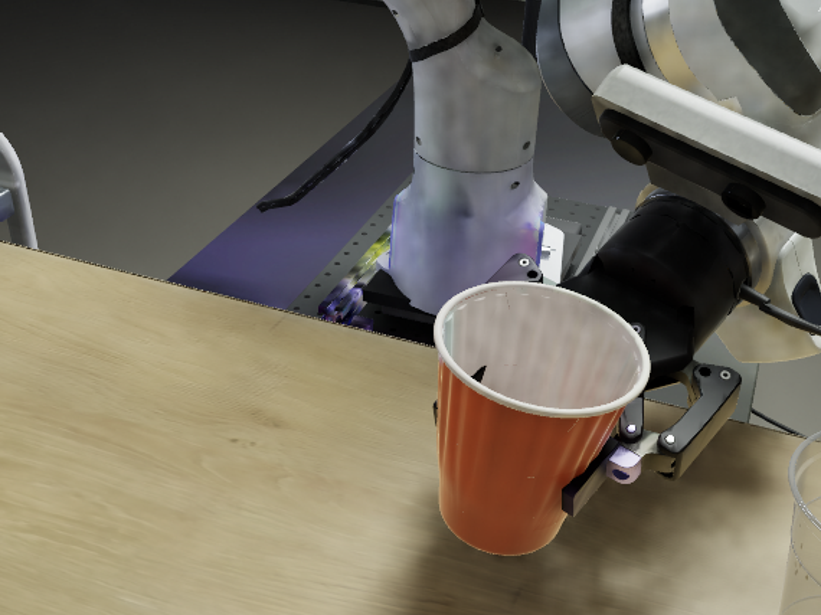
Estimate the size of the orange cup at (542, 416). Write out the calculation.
Real size ≈ 12.8 cm
Opposite edges: (539, 283), (546, 544)
Size in pixels = √((546 - 539)² + (544 - 283)²) = 261 px
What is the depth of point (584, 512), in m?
0.606
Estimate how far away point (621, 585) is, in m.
0.560
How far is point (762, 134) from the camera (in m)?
0.494
